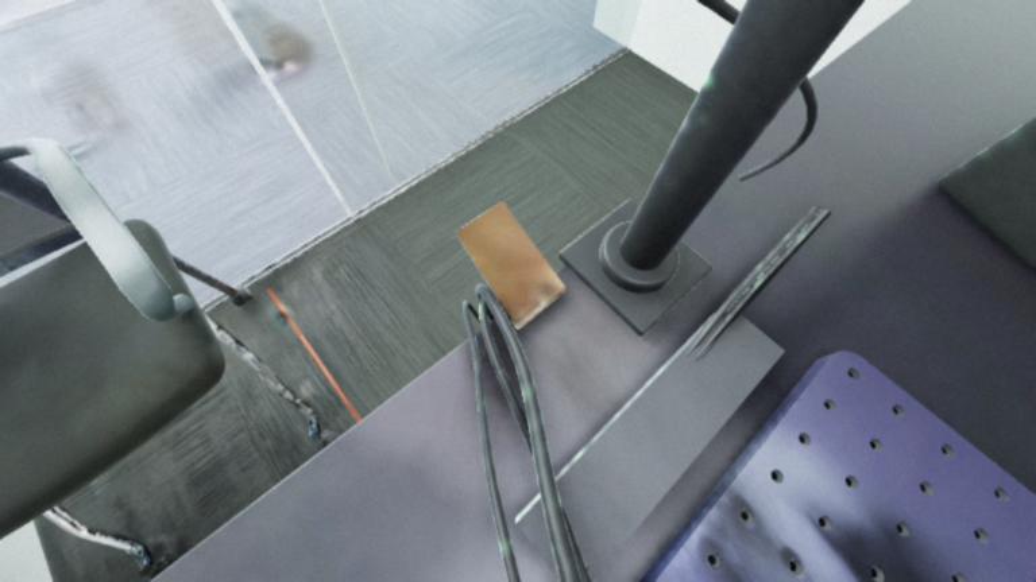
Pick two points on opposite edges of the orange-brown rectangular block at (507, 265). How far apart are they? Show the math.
Actual size: about 4.0 cm
Endpoints: (485, 281), (535, 246)
Size in pixels = sqrt((535 - 485)^2 + (281 - 246)^2) = 61 px
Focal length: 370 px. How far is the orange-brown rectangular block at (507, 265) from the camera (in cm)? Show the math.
Distance from the camera = focal length * actual size / size in pixels = 370 * 4.0 / 61 = 24.3 cm
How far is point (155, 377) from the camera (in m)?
0.566
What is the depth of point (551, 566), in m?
0.155
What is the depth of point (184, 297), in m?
0.610
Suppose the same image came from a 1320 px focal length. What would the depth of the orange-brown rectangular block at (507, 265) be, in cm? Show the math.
Distance from the camera = focal length * actual size / size in pixels = 1320 * 4.0 / 61 = 86.6 cm
